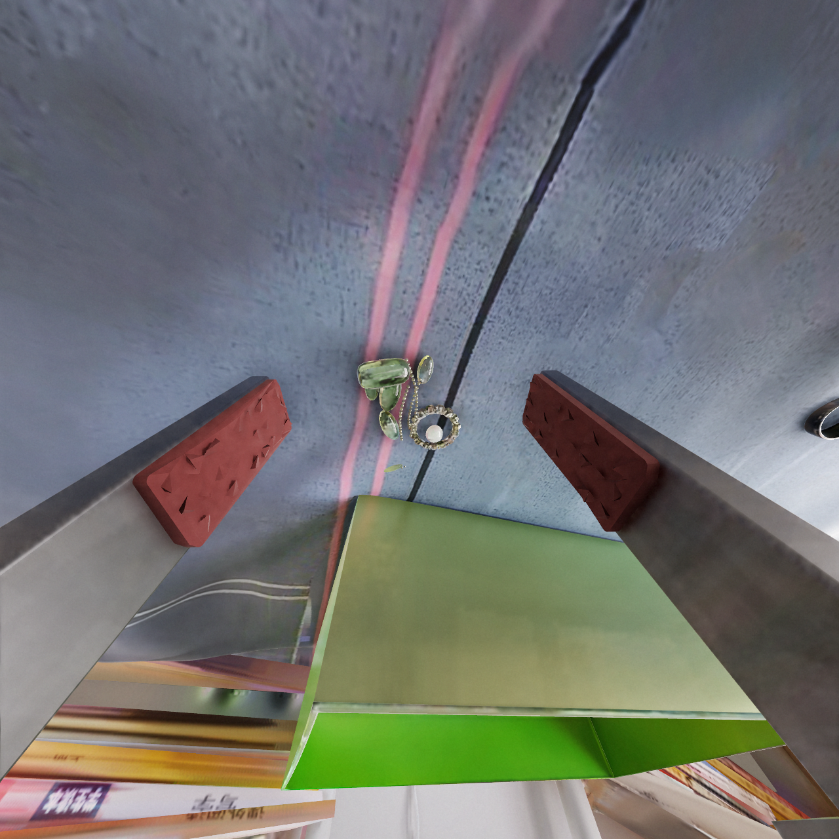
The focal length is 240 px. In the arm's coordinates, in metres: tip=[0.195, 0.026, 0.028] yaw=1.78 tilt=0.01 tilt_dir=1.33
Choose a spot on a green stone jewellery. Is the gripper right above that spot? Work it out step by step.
Green stone jewellery: at (379, 376)
Where the gripper would land: (407, 379)
Error right in the image ≈ -0.009 m
Error up in the image ≈ 0.004 m
Image right, in the arm's axes = (cos(yaw), sin(yaw)) = (cos(1.78), sin(1.78)) = (-0.208, 0.978)
Image up, in the arm's axes = (-sin(yaw), cos(yaw)) = (-0.978, -0.208)
Move = error right × image right + error up × image up = -0.009 × (-0.208, 0.978) + 0.004 × (-0.978, -0.208) = (-0.002, -0.010) m
Target = tip + move = (0.195, 0.026) + (-0.002, -0.010) = (0.193, 0.016) m
Length of the move = √((-0.002)² + (-0.010)²) = 0.010 m
Lined up (within 0.02 m)? 0.010 < 0.02, so yes
